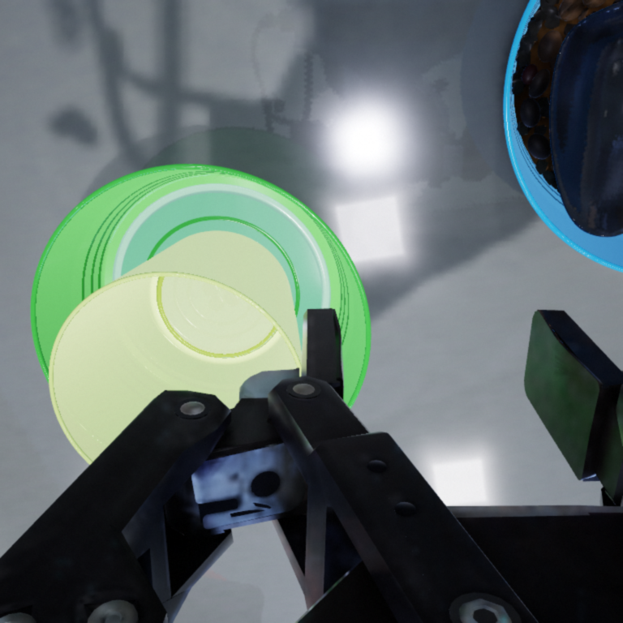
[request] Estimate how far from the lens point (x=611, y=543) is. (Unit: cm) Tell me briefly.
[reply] 9.2 cm from the camera.
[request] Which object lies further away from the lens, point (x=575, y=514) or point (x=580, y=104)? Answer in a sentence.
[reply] Point (x=580, y=104), it's more distant.
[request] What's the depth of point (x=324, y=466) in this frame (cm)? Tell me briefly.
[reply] Around 9.7 cm.
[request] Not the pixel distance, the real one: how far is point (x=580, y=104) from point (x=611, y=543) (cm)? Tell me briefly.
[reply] About 18.9 cm.
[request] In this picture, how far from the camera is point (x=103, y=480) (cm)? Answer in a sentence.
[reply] I'd say 9.8 cm.
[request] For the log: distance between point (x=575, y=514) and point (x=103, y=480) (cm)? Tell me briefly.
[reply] About 6.4 cm apart.
